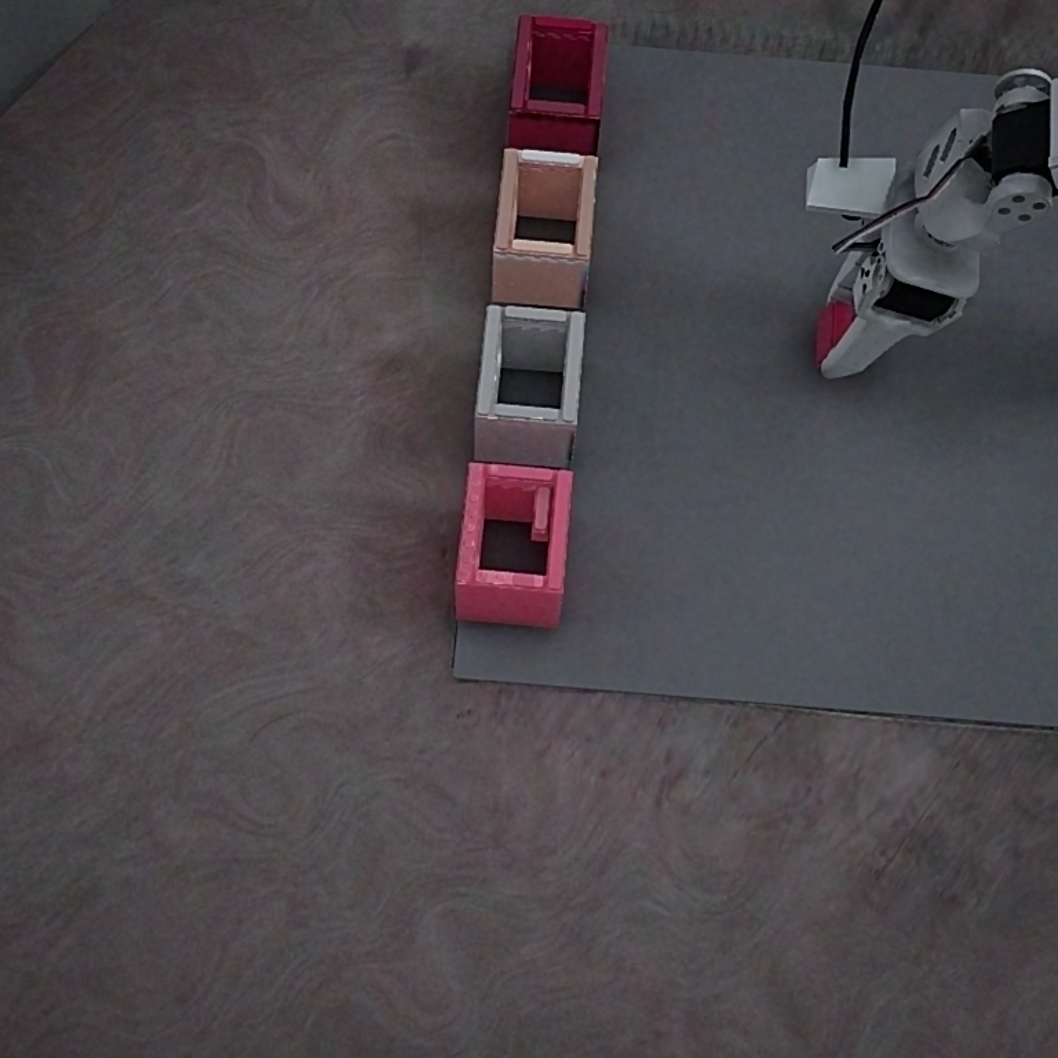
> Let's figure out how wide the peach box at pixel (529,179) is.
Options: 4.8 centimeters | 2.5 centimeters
4.8 centimeters
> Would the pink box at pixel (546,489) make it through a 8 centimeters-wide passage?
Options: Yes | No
Yes
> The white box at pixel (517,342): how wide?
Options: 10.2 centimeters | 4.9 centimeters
4.9 centimeters
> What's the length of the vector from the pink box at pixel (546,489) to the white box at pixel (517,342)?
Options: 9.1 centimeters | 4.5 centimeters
9.1 centimeters
